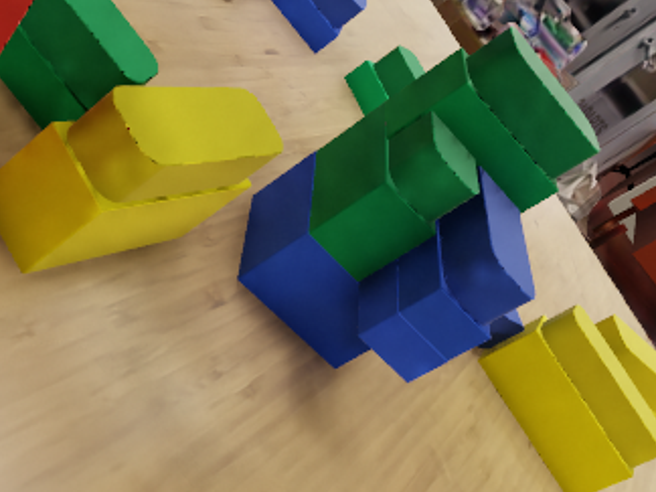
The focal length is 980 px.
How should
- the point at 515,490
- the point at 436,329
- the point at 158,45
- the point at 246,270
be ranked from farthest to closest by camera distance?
the point at 515,490 → the point at 158,45 → the point at 246,270 → the point at 436,329

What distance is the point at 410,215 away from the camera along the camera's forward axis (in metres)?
0.38

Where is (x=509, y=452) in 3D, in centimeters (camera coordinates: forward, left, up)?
(53.4, -9.6, -11.0)

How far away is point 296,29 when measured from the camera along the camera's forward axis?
613 millimetres

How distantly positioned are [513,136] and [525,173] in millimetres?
18

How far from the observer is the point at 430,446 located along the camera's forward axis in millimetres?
461

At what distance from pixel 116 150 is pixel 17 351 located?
0.07 metres

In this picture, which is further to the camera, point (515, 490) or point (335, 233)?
point (515, 490)

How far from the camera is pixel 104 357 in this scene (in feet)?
1.00

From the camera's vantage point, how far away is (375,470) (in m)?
0.41

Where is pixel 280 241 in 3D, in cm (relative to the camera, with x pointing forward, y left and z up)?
(39.4, 1.9, 0.2)

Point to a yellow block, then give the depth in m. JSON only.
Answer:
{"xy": [112, 150], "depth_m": 0.277}

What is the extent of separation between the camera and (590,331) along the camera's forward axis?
0.56 metres

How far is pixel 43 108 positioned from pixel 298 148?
0.659 ft

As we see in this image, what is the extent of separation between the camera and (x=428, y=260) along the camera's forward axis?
374 millimetres

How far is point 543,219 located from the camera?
865mm

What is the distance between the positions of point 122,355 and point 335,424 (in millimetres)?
118

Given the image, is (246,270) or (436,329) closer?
(436,329)

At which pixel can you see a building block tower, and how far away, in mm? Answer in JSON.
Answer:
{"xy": [302, 282], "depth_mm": 397}

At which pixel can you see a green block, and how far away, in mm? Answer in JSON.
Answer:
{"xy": [493, 110], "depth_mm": 387}
